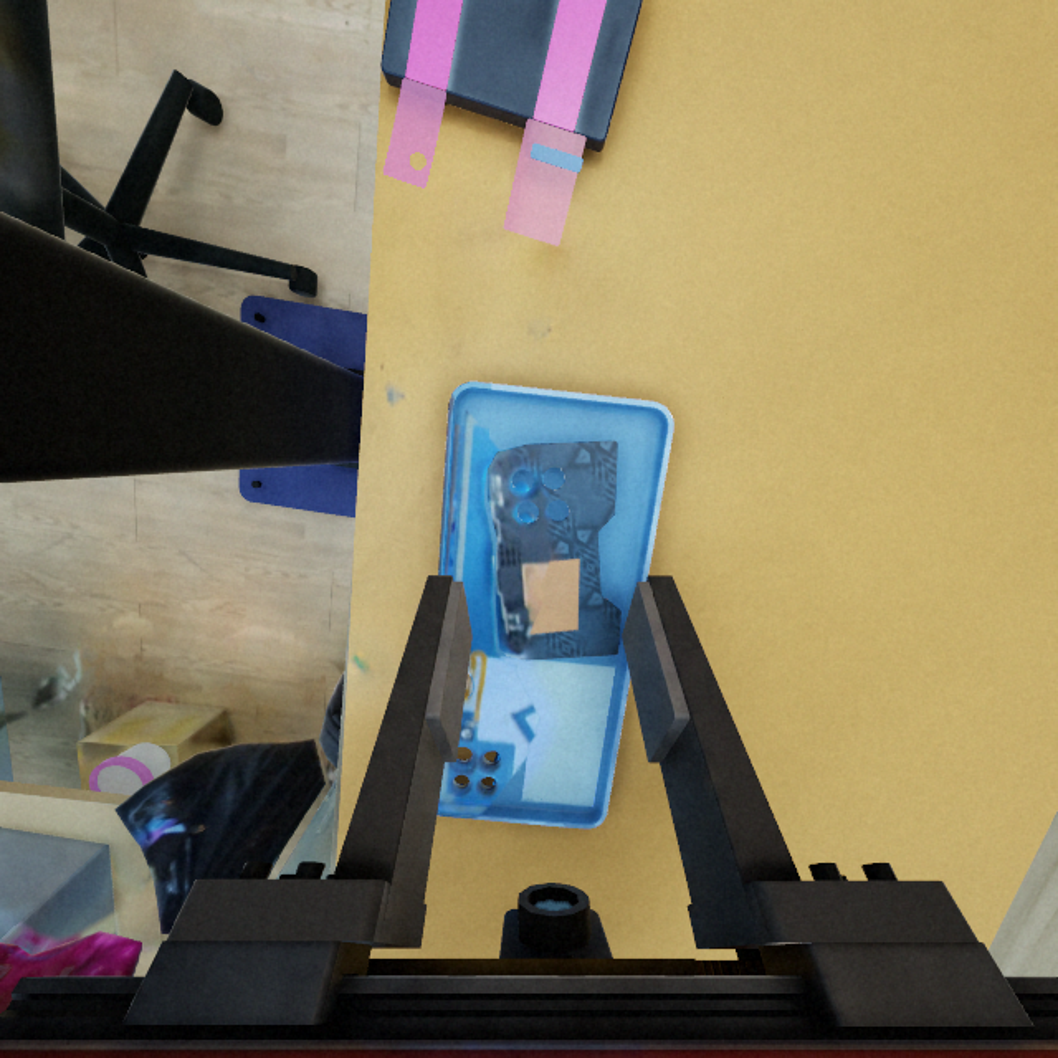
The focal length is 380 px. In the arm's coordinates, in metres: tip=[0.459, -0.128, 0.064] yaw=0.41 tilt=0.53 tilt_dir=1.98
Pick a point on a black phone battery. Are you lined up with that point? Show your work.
Black phone battery: at (559, 66)
Where the gripper would land: (545, 585)
Offset right in the picture ≈ 0.004 m
Offset up in the picture ≈ 0.149 m
Picture right, in the arm's axes = (cos(yaw), sin(yaw)) = (cos(0.41), sin(0.41)) = (0.917, 0.399)
Picture up, in the arm's axes = (-sin(yaw), cos(yaw)) = (-0.399, 0.917)
Move = offset right × picture right + offset up × picture up = 0.004 × (0.917, 0.399) + 0.149 × (-0.399, 0.917) = (-0.056, 0.138) m
Target = tip + move = (0.459, -0.128) + (-0.056, 0.138) = (0.403, 0.010) m
Distance to move = √((-0.056)² + 0.138²) = 0.149 m
Lined up (within 0.02 m)? 0.149 ≥ 0.02, so no
